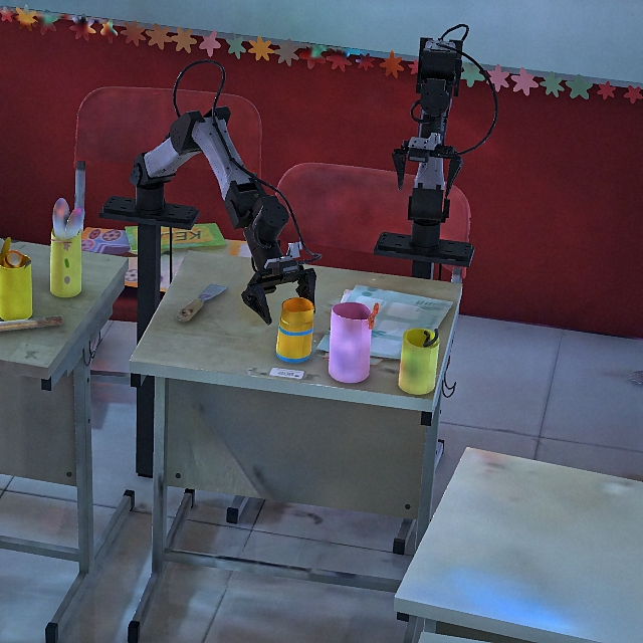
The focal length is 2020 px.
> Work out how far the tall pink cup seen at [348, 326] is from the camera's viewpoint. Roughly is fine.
3.8 meters
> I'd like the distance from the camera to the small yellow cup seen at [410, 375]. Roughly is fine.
3.8 meters
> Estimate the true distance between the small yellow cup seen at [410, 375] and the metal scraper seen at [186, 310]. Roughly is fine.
0.5 meters
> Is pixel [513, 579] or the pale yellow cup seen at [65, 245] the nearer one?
pixel [513, 579]
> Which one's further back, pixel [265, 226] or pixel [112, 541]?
pixel [112, 541]
